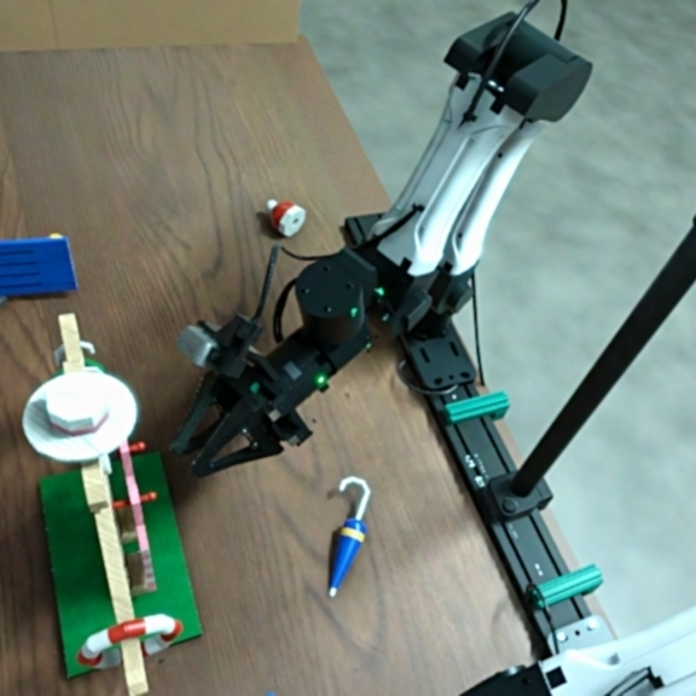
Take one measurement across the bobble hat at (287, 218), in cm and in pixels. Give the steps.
True size ≈ 5.1 cm
Edges: (266, 204), (299, 226)
Size in the image = √((299 − 266)² + (226 − 204)²) = 40 px
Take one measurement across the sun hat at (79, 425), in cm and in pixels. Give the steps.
True size ≈ 6.2 cm
Edges: (79, 372), (79, 461)
Size in the image = 461 − 372 = 89 px
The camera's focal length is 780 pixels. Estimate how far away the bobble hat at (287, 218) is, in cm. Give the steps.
Depth = focal length × true size ÷ size in the image = 780 × 5.1 ÷ 40 = 99.4 cm
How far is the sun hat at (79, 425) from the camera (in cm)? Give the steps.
Depth = focal length × true size ÷ size in the image = 780 × 6.2 ÷ 89 = 54.3 cm
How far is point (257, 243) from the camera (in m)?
1.043
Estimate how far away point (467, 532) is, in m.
0.871
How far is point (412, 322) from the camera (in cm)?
77.4
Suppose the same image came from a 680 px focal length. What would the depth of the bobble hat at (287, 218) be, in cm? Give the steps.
Depth = focal length × true size ÷ size in the image = 680 × 5.1 ÷ 40 = 86.7 cm
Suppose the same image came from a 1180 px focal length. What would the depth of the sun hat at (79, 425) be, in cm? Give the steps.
Depth = focal length × true size ÷ size in the image = 1180 × 6.2 ÷ 89 = 82.2 cm
